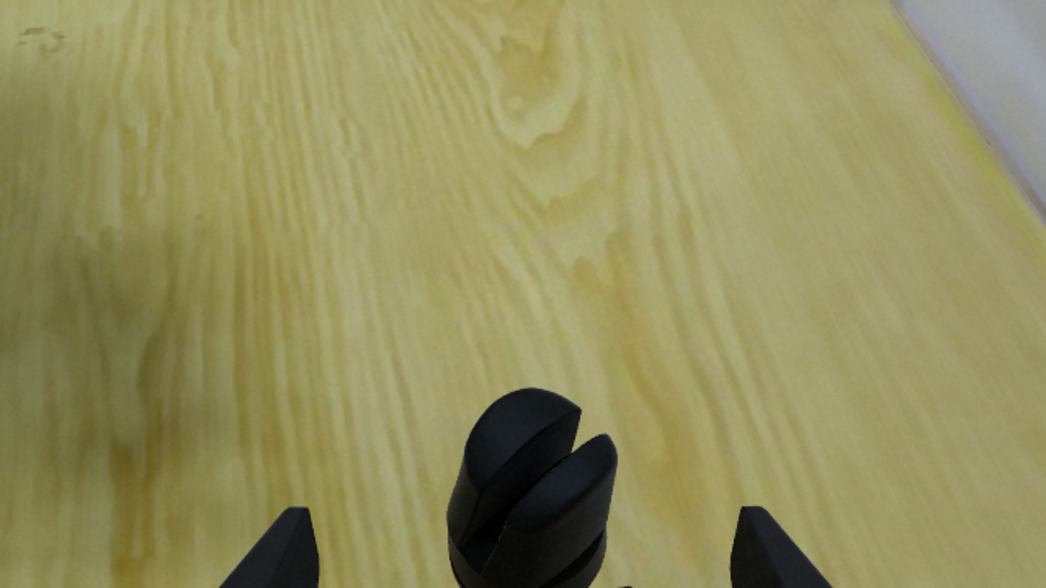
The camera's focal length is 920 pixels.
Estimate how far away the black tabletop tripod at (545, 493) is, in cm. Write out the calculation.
Real size ≈ 2.1 cm
Edges: (456, 481), (611, 503)
Size in pixels = √((611 − 456)² + (503 − 481)²) = 157 px
Depth = focal length × real size / size in pixels = 920 × 2.1 / 157 = 12.3 cm
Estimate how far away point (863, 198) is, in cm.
39.4
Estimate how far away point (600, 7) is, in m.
0.47
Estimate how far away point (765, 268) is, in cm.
37.3
